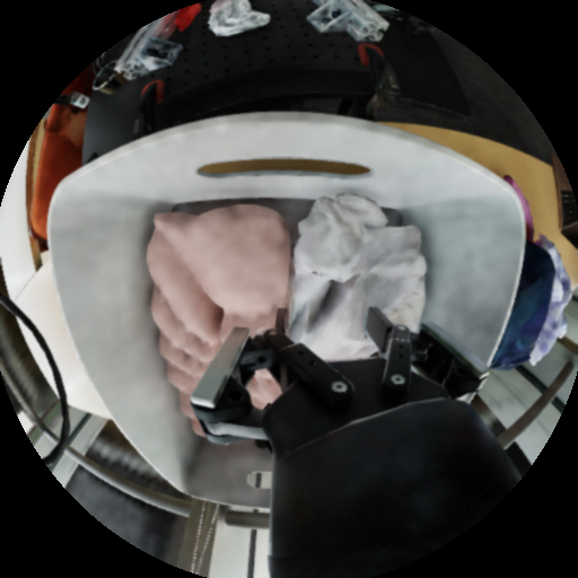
If I'm looking through this camera, how far away is the spot at pixel (342, 418)? Answer: 0.062 m.
If I'm looking through this camera, how far away is the spot at pixel (263, 89)? Answer: 0.150 m.
If I'm looking through this camera, how far away is the spot at pixel (147, 437)? Answer: 0.140 m.
If I'm looking through this camera, how far away is the spot at pixel (464, 257)? Answer: 0.116 m.
If I'm looking through this camera, how far away is the spot at pixel (396, 445)? Answer: 0.029 m.
If I'm looking through this camera, how far away is the spot at pixel (406, 220)? Answer: 0.194 m.
Depth estimate for the spot at pixel (385, 351), please. Answer: 0.132 m.
The spot at pixel (406, 220) to the spot at pixel (464, 257), how far? Answer: 0.094 m.
